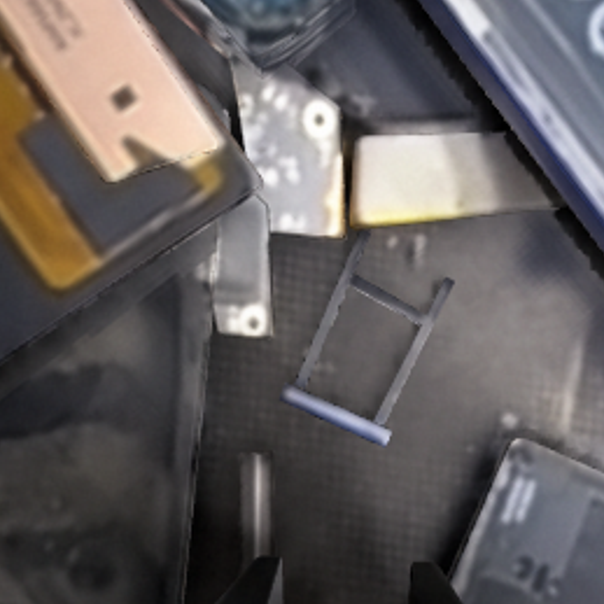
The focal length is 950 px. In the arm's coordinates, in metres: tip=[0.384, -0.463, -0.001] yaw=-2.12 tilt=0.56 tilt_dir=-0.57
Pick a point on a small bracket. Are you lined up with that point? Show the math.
Small bracket: pixel (236, 253)
Spot straight below the gripper: (347, 580)
Offset right in the image: about -0.016 m
Offset up in the image: about 0.043 m
Image right, in the arm's axes = (cos(yaw), sin(yaw)) = (cos(-2.12), sin(-2.12)) = (-0.522, -0.853)
Image up, in the arm's axes = (-sin(yaw), cos(yaw)) = (0.853, -0.522)
Move = offset right * image right + offset up * image up = -0.016 * (-0.522, -0.853) + 0.043 * (0.853, -0.522) = (0.045, -0.009) m
New position = tip + move = (0.384, -0.463) + (0.045, -0.009) = (0.429, -0.472) m
Length of the move = sqrt(0.045^2 + (-0.009)^2) = 0.046 m
Lined up (within 0.02 m)? 0.046 >= 0.02, so no
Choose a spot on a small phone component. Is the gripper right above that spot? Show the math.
Small phone component: pixel (423, 173)
Spot straight below the gripper: (347, 580)
Offset right in the image: about 0.009 m
Offset up in the image: about 0.056 m
Image right, in the arm's axes = (cos(yaw), sin(yaw)) = (cos(-2.12), sin(-2.12)) = (-0.522, -0.853)
Image up, in the arm's axes = (-sin(yaw), cos(yaw)) = (0.853, -0.522)
Move = offset right * image right + offset up * image up = 0.009 * (-0.522, -0.853) + 0.056 * (0.853, -0.522) = (0.043, -0.037) m
New position = tip + move = (0.384, -0.463) + (0.043, -0.037) = (0.427, -0.500) m
Length of the move = sqrt(0.043^2 + (-0.037)^2) = 0.057 m
Lined up (within 0.02 m)? 0.057 >= 0.02, so no
